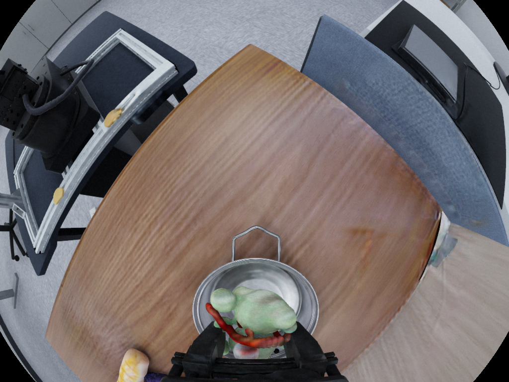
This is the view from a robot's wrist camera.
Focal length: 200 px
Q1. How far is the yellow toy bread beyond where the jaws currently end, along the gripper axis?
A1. 1.3 centimetres

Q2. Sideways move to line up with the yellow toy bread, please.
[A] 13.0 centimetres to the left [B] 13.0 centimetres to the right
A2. A

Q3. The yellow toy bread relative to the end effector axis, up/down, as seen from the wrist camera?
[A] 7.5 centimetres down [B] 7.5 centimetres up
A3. A

